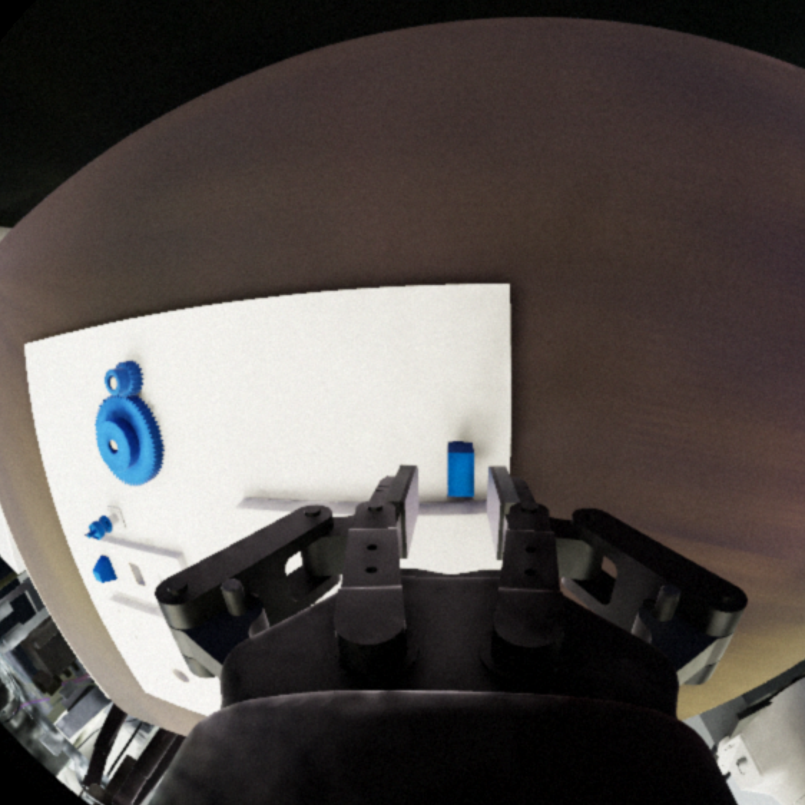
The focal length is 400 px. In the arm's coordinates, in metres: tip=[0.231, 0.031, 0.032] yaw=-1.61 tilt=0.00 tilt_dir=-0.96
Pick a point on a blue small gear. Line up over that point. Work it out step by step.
Blue small gear: pixel (131, 376)
Where the gripper would land: (453, 474)
Gap right in the picture ~ -0.192 m
Gap up in the picture ~ 0.044 m
Picture right, in the arm's axes = (cos(yaw), sin(yaw)) = (cos(-1.61), sin(-1.61)) = (-0.039, -0.999)
Picture up, in the arm's axes = (-sin(yaw), cos(yaw)) = (0.999, -0.039)
Move = gap right * picture right + gap up * picture up = -0.192 * (-0.039, -0.999) + 0.044 * (0.999, -0.039) = (0.051, 0.190) m
New position = tip + move = (0.231, 0.031) + (0.051, 0.190) = (0.282, 0.221) m
Distance to move = sqrt(0.051**2 + 0.190**2) = 0.197 m
Already lined up (within 0.02 m)? 0.197 >= 0.02, so no
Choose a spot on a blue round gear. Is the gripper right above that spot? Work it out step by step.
Blue round gear: pixel (138, 430)
Where the gripper would land: (453, 474)
Gap right in the picture ~ -0.193 m
Gap up in the picture ~ 0.009 m
Picture right, in the arm's axes = (cos(yaw), sin(yaw)) = (cos(-1.61), sin(-1.61)) = (-0.039, -0.999)
Picture up, in the arm's axes = (-sin(yaw), cos(yaw)) = (0.999, -0.039)
Move = gap right * picture right + gap up * picture up = -0.193 * (-0.039, -0.999) + 0.009 * (0.999, -0.039) = (0.017, 0.192) m
New position = tip + move = (0.231, 0.031) + (0.017, 0.192) = (0.248, 0.223) m
Distance to move = sqrt(0.017**2 + 0.192**2) = 0.193 m
Lined up (within 0.02 m)? 0.193 >= 0.02, so no
